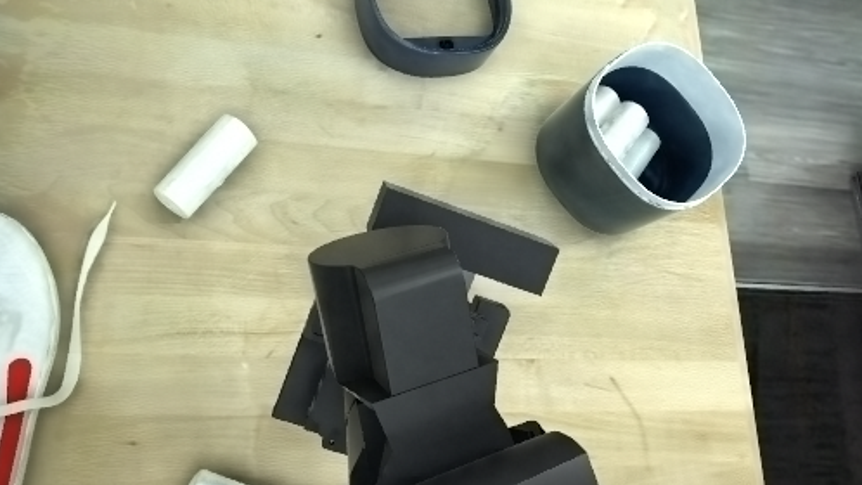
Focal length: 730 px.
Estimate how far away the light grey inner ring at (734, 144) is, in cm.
60.1
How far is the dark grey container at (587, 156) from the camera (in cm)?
61.4
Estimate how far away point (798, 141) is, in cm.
191.7
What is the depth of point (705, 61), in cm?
190.7
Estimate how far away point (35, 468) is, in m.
0.48
